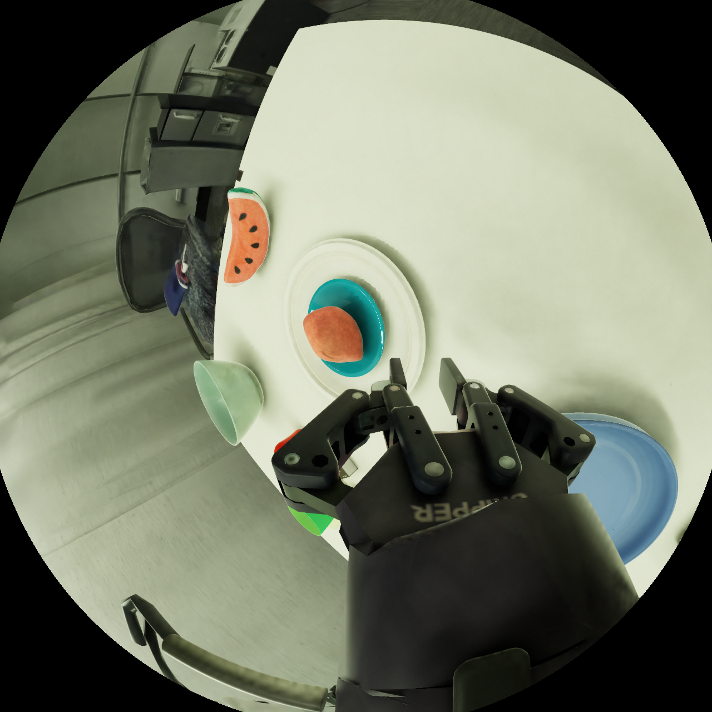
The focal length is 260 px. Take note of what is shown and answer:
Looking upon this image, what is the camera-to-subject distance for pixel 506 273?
0.153 meters

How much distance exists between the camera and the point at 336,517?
7.6cm

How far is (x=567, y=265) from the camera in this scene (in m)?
0.123

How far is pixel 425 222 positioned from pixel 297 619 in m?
1.079

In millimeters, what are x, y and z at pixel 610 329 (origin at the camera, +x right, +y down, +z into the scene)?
(174, -18, 114)

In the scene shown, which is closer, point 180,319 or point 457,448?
point 457,448

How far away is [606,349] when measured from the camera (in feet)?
0.392

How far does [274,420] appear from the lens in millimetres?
459

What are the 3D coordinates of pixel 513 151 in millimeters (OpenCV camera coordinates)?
(108, -140, 113)

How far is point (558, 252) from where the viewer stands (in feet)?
0.406

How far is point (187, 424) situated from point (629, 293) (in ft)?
3.837

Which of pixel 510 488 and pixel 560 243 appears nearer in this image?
pixel 510 488

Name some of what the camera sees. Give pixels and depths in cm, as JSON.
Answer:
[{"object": "reddish-orange plush fruit", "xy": [336, 329], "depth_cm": 21.0}, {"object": "watermelon plushie", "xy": [245, 256], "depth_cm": 28.1}, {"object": "light green bowl", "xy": [233, 417], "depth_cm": 35.5}]

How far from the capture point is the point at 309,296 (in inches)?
11.04

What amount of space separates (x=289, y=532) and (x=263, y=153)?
103.3 cm

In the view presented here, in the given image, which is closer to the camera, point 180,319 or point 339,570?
point 339,570

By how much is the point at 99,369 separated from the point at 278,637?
132.6cm

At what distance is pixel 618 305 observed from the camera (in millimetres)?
105
